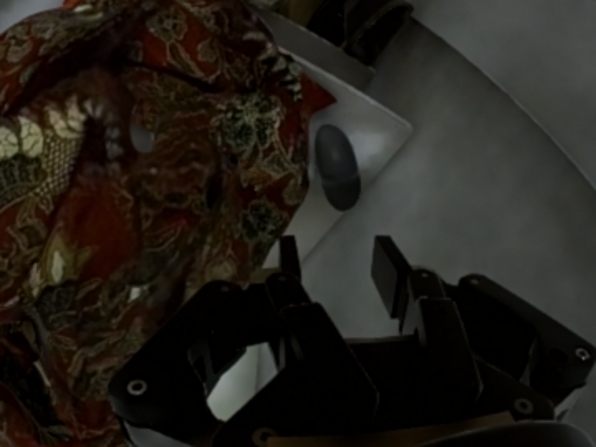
Moving straight along its axis, the tool tip reaches the level of the spot at 146,336 after 6.5 cm.
Projected onto the approach axis, the distance from the fingertips to the spot at 376,116 comes to 25.8 cm.
The approach depth from the fingertips to the spot at 580,131 is about 3.3 cm.
The lateral correction needed for the spot at 580,131 is to the right.
Measured against the claw, the spot at 146,336 lies left.
To face the spot at 376,116 head-on, the hand should translate 8.8 cm right and 4.1 cm up.
On the wrist cam picture, the spot at 580,131 is away from where the fingers aim, vertically, by 6.5 cm up.
